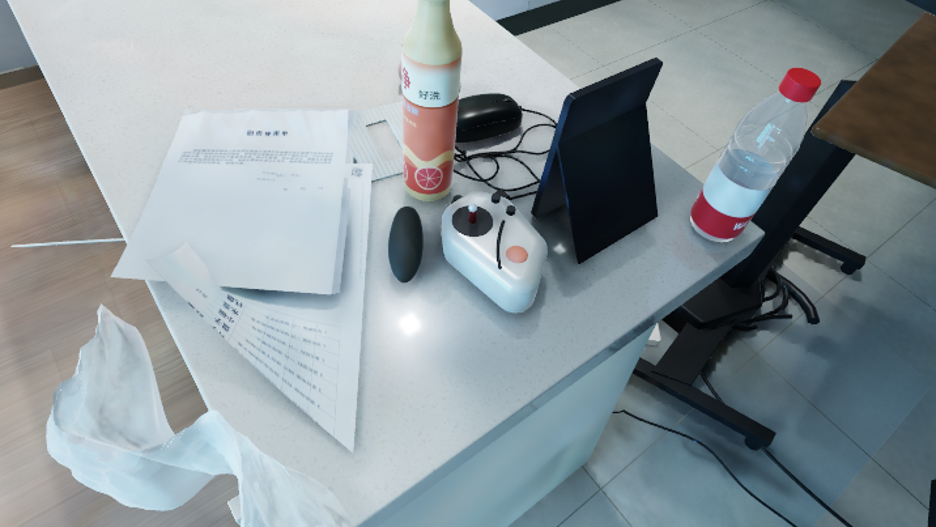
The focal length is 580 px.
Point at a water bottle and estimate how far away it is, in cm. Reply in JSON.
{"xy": [751, 162], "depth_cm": 56.5}
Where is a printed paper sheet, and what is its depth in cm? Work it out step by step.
Position in the image: (315, 352)
Opposite edges: (180, 295), (363, 308)
Apparent size = √((363 - 180)² + (308 - 295)²) = 183 px
Real size ≈ 15.6 cm
Distance from the camera = focal length × real size / apparent size = 580 × 15.6 / 183 = 49.4 cm
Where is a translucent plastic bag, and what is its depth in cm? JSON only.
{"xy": [141, 455], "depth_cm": 37.5}
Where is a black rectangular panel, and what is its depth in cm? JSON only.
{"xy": [607, 149], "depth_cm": 59.9}
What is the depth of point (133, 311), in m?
1.46
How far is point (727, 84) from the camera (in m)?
2.38
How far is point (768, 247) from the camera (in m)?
1.44
